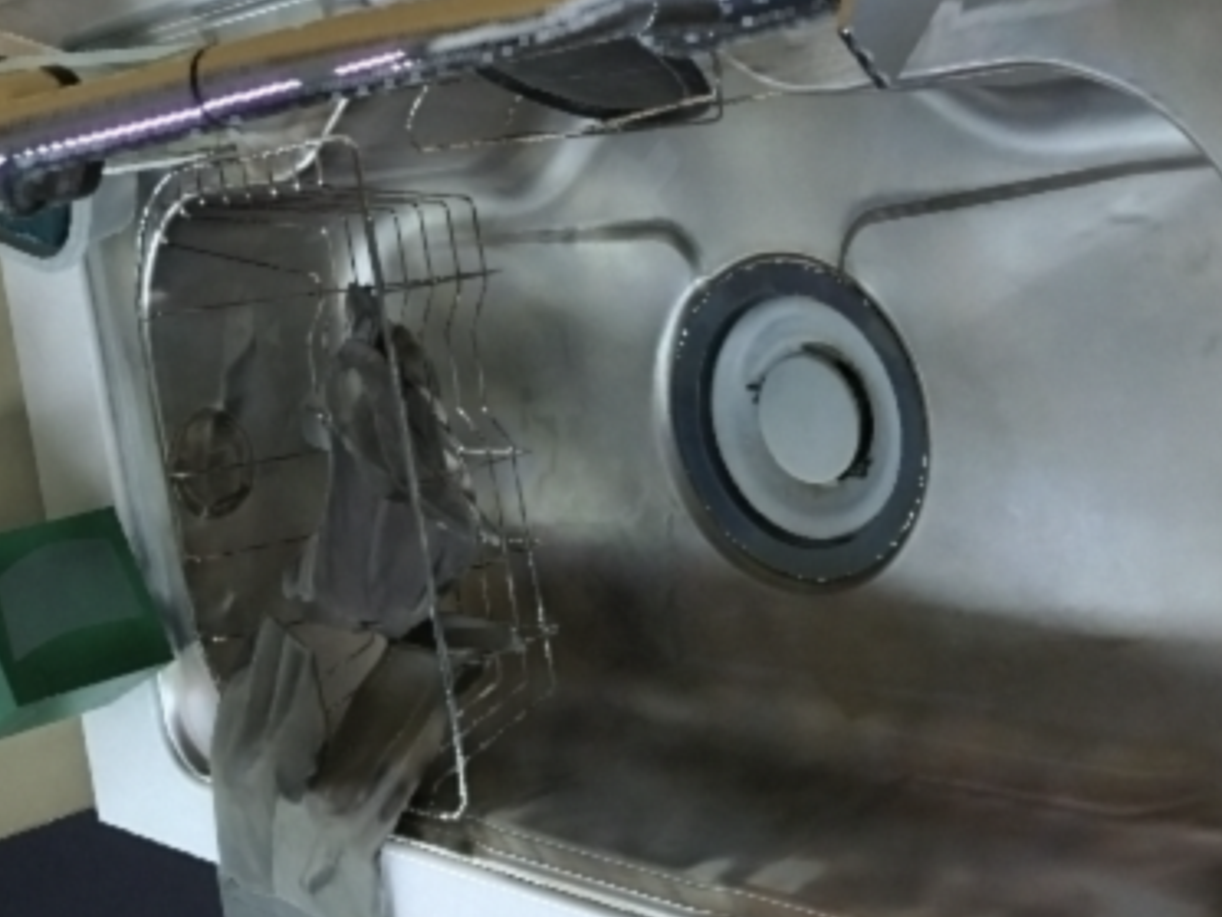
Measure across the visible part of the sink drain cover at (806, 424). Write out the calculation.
Physical size ~ 14.0 cm
Opposite edges: (806, 296), (806, 534)
Apparent size = 534 - 296 = 238 px
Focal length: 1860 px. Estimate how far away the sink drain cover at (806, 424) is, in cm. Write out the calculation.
Depth = focal length * physical size / apparent size = 1860 * 14.0 / 238 = 109.4 cm
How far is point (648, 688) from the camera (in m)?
1.18
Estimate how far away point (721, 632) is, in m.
1.13
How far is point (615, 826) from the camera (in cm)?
100.6
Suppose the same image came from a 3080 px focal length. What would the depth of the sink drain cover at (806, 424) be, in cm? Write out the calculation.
Depth = focal length * physical size / apparent size = 3080 * 14.0 / 238 = 181.2 cm
